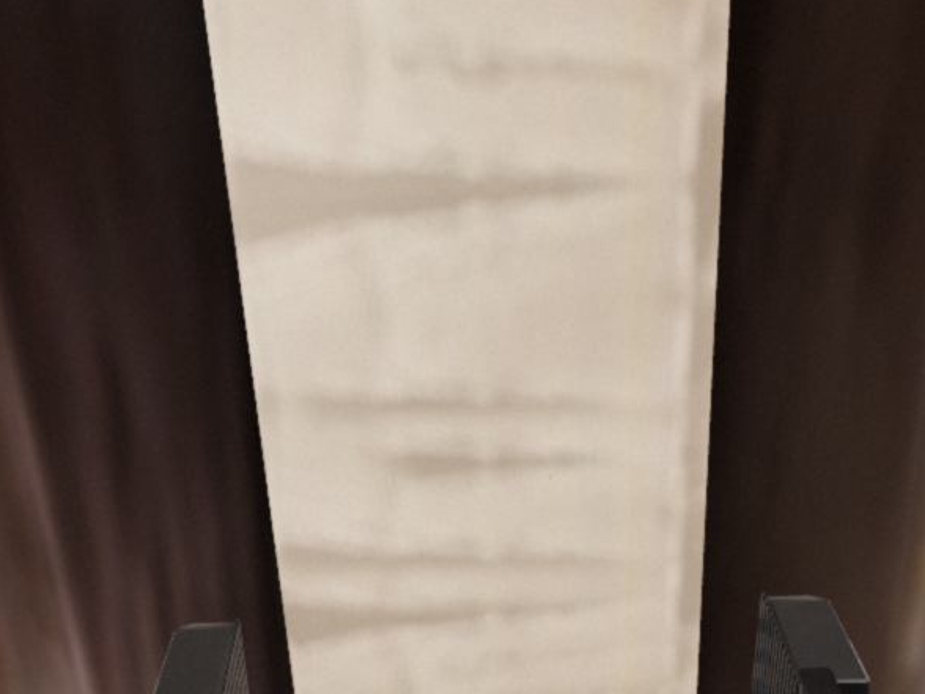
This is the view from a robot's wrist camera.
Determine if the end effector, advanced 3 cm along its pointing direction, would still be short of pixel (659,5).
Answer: no
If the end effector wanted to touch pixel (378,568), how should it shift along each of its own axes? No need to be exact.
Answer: The hand-frame displacement from the fingertips to pixel (378,568) is 2 cm to the left, 0 cm up and 1 cm forward.
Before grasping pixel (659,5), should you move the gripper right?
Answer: yes
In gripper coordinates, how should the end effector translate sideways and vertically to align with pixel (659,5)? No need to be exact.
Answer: Aligning the claw with pixel (659,5) in the gripper's frame takes 2 cm to the right and 9 cm up.
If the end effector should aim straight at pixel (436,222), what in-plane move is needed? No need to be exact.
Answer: To point right at pixel (436,222), I need to shift 1 cm to the left and 6 cm up.
